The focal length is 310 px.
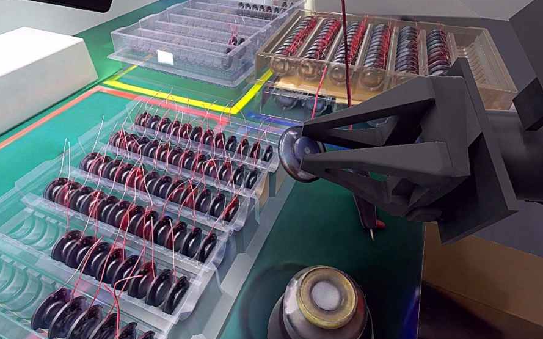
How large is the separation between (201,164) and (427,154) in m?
0.319

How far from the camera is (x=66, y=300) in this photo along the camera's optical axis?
0.301 m

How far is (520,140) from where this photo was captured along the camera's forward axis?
0.575ft

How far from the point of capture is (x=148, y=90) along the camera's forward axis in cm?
64.2

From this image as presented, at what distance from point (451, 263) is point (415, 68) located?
58.8cm

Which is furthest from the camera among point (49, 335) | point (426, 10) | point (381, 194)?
point (426, 10)

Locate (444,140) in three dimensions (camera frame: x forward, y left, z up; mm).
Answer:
(170, -94, 16)

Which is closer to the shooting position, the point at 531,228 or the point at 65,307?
the point at 65,307

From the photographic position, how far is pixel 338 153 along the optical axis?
18.6cm

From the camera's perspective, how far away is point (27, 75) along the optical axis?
1.758 ft

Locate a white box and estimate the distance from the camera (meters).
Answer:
(38, 75), 0.553 meters

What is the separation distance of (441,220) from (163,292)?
25.5 cm

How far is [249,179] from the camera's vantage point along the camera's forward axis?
401mm

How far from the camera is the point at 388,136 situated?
0.214m

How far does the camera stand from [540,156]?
0.573 feet

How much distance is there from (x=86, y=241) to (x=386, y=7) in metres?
0.827

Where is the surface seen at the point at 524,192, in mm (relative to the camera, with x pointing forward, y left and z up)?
(186, -150, -13)

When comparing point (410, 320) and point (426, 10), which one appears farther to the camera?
point (426, 10)
